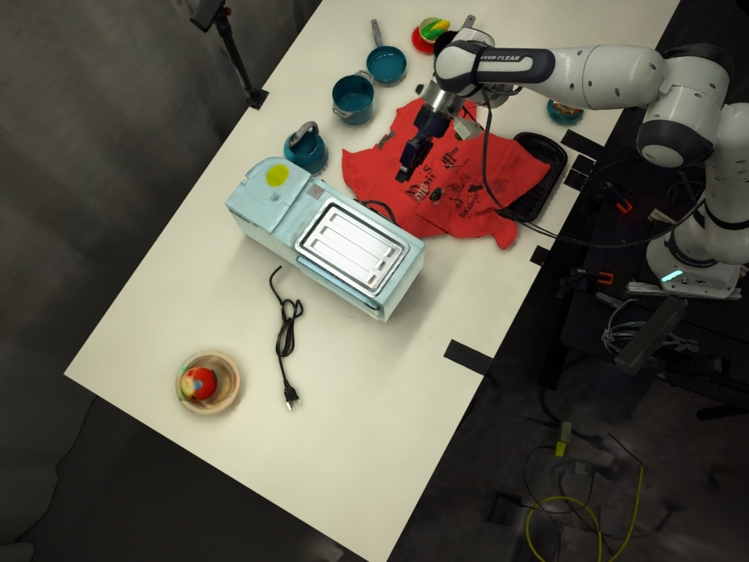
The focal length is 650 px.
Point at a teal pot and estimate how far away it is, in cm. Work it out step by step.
Pixel: (358, 107)
Endpoints: (353, 74), (353, 125)
Apparent span = 125 - 74 = 51 px
True span ≈ 13.4 cm
Distance = focal length × true span / apparent span = 650 × 13.4 / 51 = 170.8 cm
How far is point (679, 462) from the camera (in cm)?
226.7
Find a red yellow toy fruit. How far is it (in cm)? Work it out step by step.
Pixel: (192, 386)
Endpoints: (181, 383), (217, 383)
Apparent span = 217 - 181 = 36 px
True span ≈ 8.3 cm
Distance = focal length × true span / apparent span = 650 × 8.3 / 36 = 149.9 cm
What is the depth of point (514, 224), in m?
1.671
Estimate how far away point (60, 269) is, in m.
1.849
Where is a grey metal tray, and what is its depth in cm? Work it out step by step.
Pixel: (338, 226)
Endpoints: (311, 220), (394, 273)
Apparent span = √((394 - 311)² + (273 - 220)²) = 98 px
True span ≈ 22.9 cm
Distance = focal length × true span / apparent span = 650 × 22.9 / 98 = 151.9 cm
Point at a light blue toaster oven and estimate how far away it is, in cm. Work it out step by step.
Pixel: (257, 209)
Endpoints: (245, 173), (411, 282)
Apparent span = √((411 - 245)² + (282 - 173)²) = 199 px
True span ≈ 47.0 cm
Distance = focal length × true span / apparent span = 650 × 47.0 / 199 = 153.5 cm
